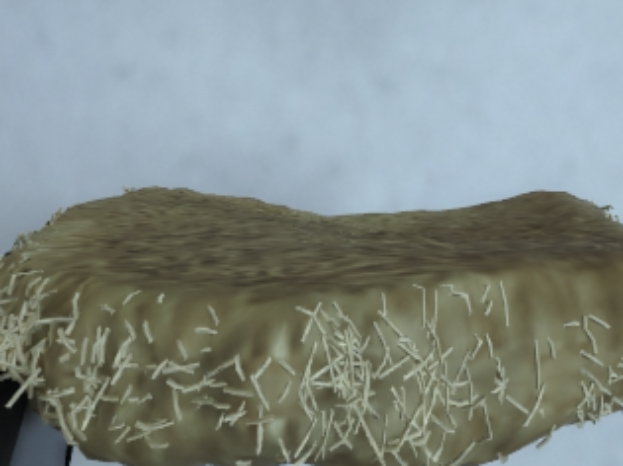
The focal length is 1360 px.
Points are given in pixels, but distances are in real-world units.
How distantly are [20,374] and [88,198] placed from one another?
0.155 meters

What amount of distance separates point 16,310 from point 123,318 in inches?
0.83

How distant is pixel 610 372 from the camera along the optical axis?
0.118m

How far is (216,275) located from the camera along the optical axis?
0.123 meters

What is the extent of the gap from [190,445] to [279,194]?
16.7 centimetres

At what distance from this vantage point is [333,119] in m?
0.276

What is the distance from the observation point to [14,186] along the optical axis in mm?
280

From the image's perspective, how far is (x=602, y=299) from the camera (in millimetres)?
122

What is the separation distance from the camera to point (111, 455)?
0.118 meters

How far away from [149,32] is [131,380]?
0.170 metres

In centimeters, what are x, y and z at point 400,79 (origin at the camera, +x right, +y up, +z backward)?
(1.8, 3.1, -27.4)

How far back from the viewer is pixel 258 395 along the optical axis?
107 mm

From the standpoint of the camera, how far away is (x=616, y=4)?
271 millimetres

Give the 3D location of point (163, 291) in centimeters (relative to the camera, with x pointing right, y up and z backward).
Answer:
(-1.3, -0.5, -11.7)

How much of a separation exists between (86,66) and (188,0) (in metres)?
0.025

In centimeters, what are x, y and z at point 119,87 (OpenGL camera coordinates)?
(-3.9, 3.0, -27.7)

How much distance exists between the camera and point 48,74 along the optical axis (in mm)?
277
